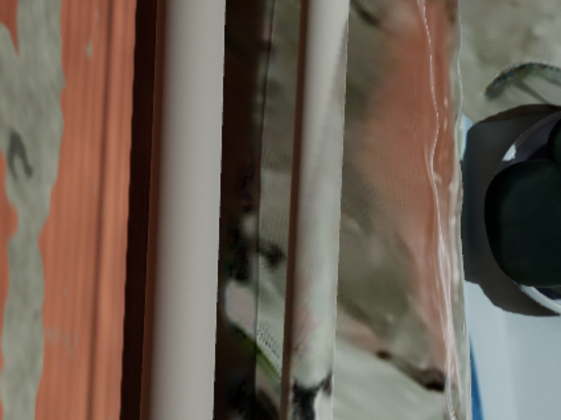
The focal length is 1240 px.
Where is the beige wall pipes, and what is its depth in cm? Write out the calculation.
Location: (193, 23)
Edge pixels: (146, 270), (217, 273)
Apparent size = sqrt((217 - 146)**2 + (273 - 270)**2) = 71 px
Physical size ~ 2.3 cm
Depth = focal length * physical size / apparent size = 1240 * 2.3 / 71 = 40.2 cm
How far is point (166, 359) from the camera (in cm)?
39.5
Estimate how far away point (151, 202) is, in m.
0.412
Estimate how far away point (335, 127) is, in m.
0.494
